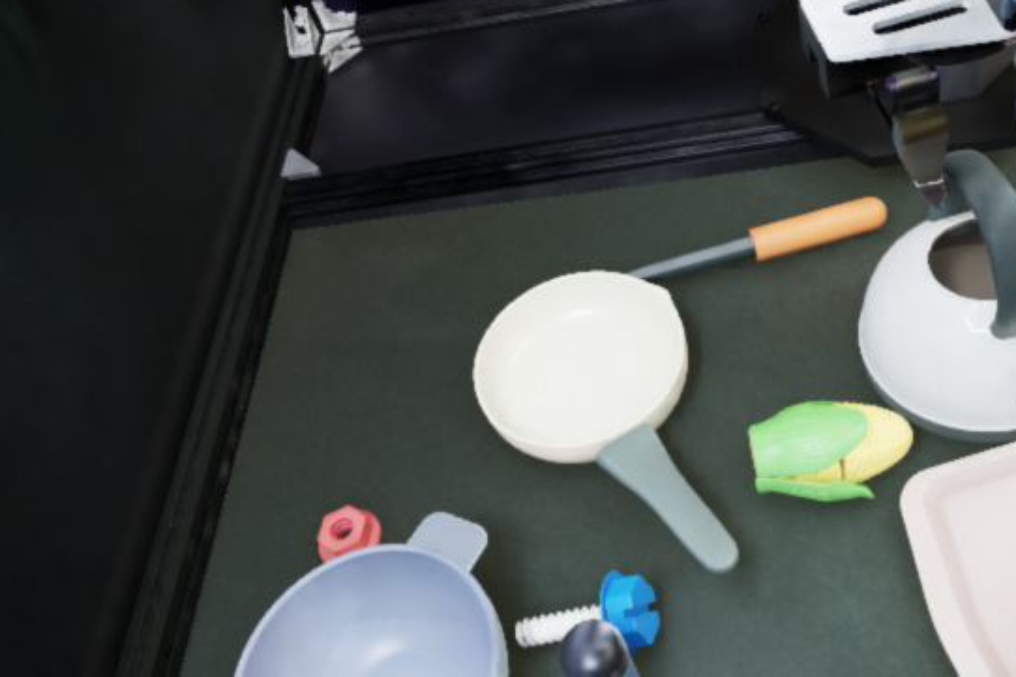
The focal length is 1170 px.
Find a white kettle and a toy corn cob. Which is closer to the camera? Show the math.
White kettle: pixel (960, 289), depth ≈ 62.8 cm
Toy corn cob: pixel (814, 434), depth ≈ 55.2 cm
Depths: 55.2 < 62.8
Closer to the camera: toy corn cob
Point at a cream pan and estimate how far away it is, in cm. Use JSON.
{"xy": [608, 330], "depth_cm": 66.8}
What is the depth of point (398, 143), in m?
0.819
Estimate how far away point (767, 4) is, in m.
0.844
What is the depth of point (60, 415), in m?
0.553
